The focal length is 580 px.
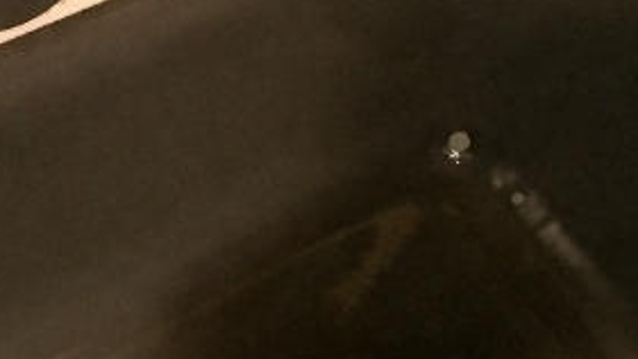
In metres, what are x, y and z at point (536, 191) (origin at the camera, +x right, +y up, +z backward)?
(0.052, -0.004, -0.157)

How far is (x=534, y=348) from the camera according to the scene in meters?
0.15

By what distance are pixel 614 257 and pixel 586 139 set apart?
28 mm

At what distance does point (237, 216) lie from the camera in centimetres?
14.4

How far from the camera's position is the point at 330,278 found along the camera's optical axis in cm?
14.8

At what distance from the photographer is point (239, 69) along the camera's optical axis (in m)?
0.12

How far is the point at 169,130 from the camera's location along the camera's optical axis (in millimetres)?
114

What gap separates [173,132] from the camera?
115mm

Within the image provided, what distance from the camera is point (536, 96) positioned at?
0.15 m

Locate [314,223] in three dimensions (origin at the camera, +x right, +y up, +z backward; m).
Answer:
(-0.002, -0.012, -0.153)

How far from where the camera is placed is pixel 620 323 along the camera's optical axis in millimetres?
147

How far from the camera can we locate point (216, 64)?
0.11m

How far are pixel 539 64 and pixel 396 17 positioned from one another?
0.120ft

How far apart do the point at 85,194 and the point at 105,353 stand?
0.140ft

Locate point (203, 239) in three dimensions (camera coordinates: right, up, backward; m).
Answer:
(-0.029, -0.015, -0.140)
